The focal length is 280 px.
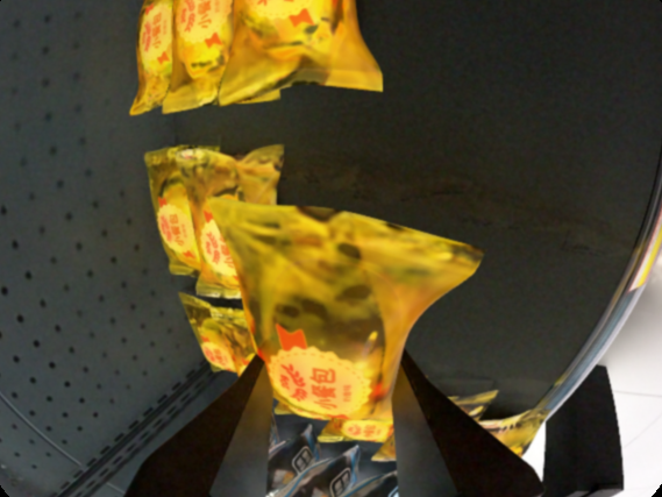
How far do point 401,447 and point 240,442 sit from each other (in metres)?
0.06

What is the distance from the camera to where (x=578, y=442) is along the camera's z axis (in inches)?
12.32

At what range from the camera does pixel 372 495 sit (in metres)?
0.24

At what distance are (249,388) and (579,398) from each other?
2.437ft

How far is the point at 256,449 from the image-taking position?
76 mm

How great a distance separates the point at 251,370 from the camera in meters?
0.09

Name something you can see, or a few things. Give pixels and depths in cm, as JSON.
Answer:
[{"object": "bun packet", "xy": [372, 290], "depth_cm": 7.6}]

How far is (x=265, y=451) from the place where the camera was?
0.09m

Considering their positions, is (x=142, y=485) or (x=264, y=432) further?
(x=264, y=432)

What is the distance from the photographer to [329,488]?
0.864 feet

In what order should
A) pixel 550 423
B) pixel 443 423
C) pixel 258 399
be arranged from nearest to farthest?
pixel 443 423 < pixel 258 399 < pixel 550 423

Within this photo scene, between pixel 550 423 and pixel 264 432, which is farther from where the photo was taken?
pixel 550 423

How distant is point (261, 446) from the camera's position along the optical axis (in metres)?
0.08

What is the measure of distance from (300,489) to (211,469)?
31.7 cm

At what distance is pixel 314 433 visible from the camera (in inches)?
13.25

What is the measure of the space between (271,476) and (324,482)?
66 mm

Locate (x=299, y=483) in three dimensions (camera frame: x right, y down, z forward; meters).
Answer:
(-0.038, 0.288, 0.260)

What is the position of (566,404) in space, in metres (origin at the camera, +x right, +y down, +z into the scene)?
(0.557, 0.374, 0.431)
